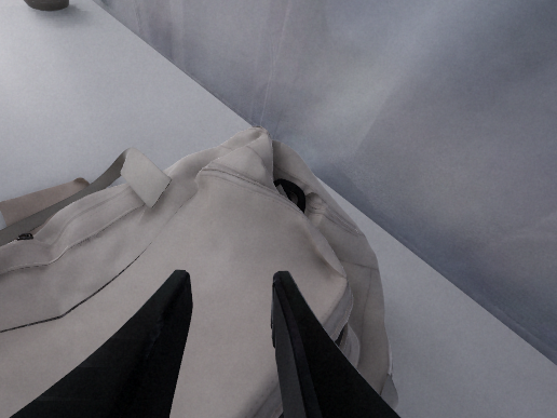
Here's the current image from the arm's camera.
> Give me the range from the camera to pixel 515,42. I need it in centimeters. No need to be exact.
28 cm.
> Find how much deeper pixel 238,45 is than pixel 63,284 in this image. I need it in centimeters. No need to be exact.
27 cm.
> Give me the depth of pixel 42,3. I need it in centimeters. No need to be exact.
57 cm.
